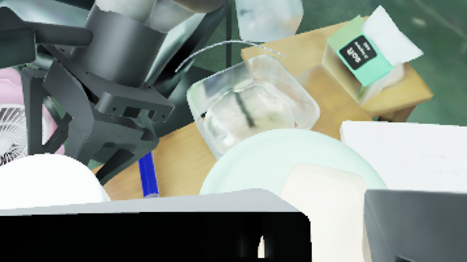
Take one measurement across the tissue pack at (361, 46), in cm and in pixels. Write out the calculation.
Real span ≈ 11.6 cm
Edge pixels: (343, 26), (388, 76)
Apparent span = √((388 - 343)² + (76 - 26)²) = 67 px
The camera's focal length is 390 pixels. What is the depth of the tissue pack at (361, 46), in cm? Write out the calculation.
Depth = focal length · real span / apparent span = 390 · 11.6 / 67 = 67.5 cm
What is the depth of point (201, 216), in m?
0.04
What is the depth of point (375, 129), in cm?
40.4
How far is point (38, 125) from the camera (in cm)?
30.9
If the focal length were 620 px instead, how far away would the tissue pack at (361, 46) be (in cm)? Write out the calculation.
Depth = focal length · real span / apparent span = 620 · 11.6 / 67 = 107.3 cm
